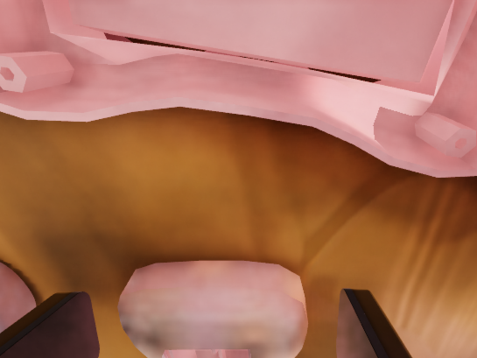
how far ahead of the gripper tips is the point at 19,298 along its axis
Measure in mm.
5 millimetres or so.
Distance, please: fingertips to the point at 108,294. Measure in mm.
roughly 40 millimetres
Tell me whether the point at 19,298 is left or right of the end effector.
Confirmed: left.
